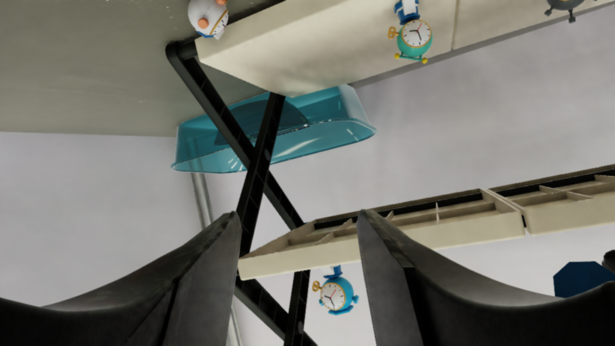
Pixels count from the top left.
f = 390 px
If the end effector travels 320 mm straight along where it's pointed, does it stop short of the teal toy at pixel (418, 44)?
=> Nope.
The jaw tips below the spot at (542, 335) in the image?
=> Nope.
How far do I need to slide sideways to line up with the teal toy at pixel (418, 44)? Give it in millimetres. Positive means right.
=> 100
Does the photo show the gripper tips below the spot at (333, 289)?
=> Nope.
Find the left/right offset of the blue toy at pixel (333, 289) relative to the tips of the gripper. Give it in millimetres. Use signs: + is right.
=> 27
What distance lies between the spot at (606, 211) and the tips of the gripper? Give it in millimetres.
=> 229
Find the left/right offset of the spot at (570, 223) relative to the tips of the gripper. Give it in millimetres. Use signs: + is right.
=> 182
